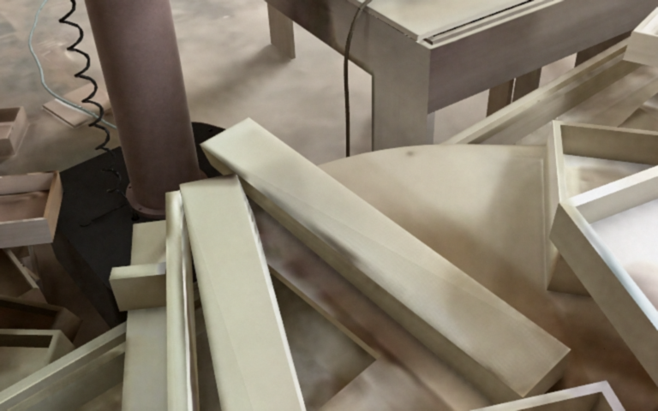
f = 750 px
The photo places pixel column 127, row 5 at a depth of 135.3 cm.
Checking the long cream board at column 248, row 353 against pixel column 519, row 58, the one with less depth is the long cream board at column 248, row 353.
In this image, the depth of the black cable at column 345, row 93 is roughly 125.1 cm.
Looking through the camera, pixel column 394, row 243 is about 68.0 cm away.
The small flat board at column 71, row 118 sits 240.6 cm from the camera.
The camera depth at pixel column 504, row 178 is 82.6 cm.
